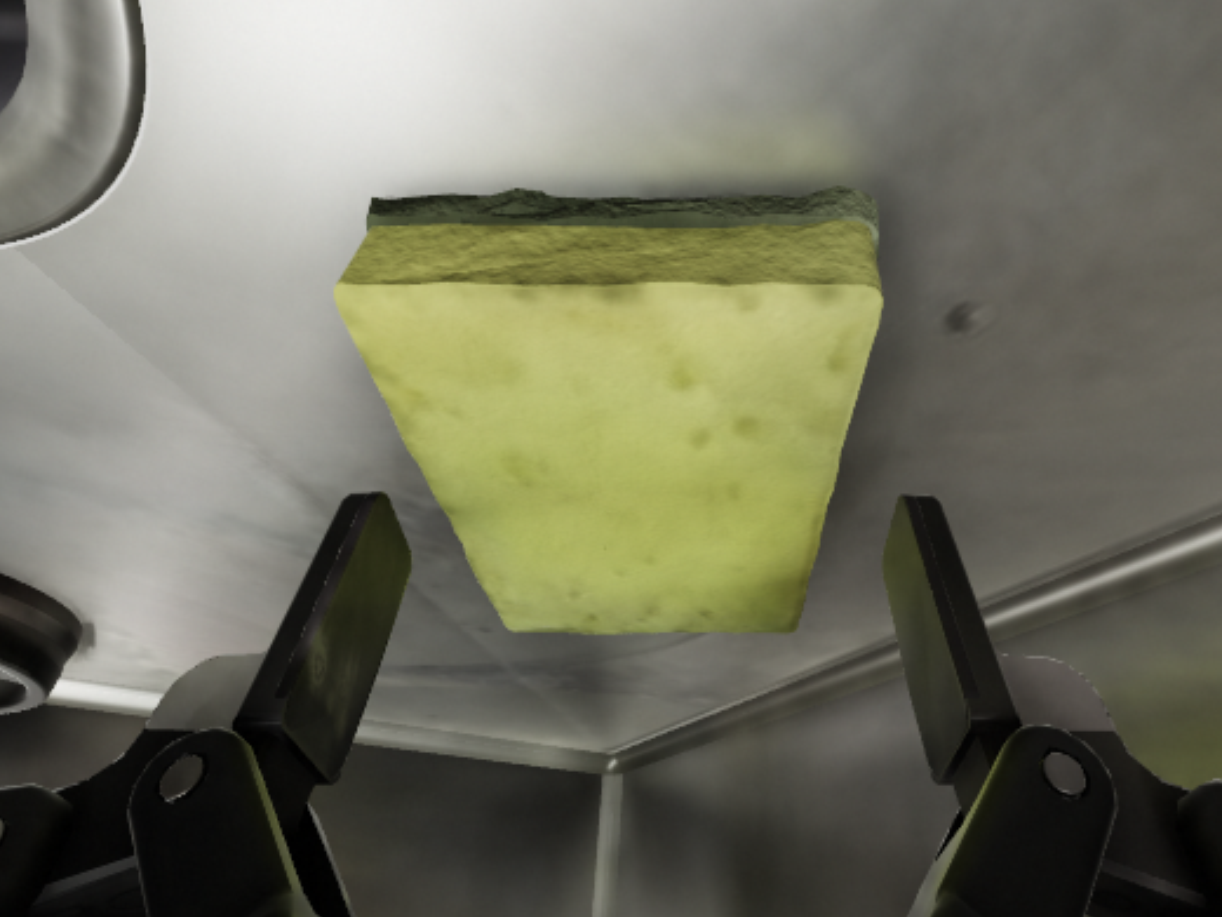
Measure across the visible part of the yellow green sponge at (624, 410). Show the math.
Physical size ≈ 6.9 cm
Edge pixels: (390, 413), (852, 409)
Apparent size = sqrt((852 - 390)^2 + (413 - 409)^2) = 462 px
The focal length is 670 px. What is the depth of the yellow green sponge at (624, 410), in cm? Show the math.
Distance from the camera = focal length * physical size / apparent size = 670 * 6.9 / 462 = 10.0 cm
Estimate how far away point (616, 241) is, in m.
0.09
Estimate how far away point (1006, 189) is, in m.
0.09
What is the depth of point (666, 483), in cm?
11.4
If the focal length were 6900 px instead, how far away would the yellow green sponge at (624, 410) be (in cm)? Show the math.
Distance from the camera = focal length * physical size / apparent size = 6900 * 6.9 / 462 = 103.1 cm
